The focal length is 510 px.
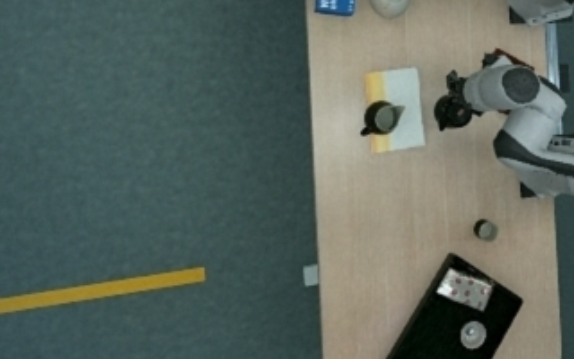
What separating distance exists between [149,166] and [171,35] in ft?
1.73

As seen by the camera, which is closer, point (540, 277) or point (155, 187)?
point (540, 277)

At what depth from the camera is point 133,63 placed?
2114mm

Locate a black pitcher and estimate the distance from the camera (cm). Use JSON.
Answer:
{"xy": [388, 115], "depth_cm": 129.3}

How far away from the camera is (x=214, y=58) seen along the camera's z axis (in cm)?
213.6

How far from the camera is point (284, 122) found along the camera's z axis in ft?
7.21

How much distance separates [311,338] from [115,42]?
146.7 cm

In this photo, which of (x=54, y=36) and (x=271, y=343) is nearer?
(x=54, y=36)

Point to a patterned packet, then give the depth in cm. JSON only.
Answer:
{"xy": [458, 289], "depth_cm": 133.5}

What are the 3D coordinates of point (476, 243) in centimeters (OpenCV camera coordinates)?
(52.9, 18.3, 137.9)

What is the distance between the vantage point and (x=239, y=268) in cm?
227.2

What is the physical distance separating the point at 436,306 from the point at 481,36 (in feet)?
2.48

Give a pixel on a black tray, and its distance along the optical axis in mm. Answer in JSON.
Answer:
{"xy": [417, 352], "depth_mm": 1398}

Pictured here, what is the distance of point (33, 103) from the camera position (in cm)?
210.7

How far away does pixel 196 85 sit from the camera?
84.48 inches

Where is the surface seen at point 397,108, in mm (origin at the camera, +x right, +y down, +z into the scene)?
(275, -177, 1239)

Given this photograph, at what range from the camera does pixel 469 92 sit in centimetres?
98.3

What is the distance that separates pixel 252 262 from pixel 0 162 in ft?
3.25

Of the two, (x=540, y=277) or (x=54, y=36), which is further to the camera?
(x=54, y=36)

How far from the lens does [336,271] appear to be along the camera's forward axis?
1.35 metres
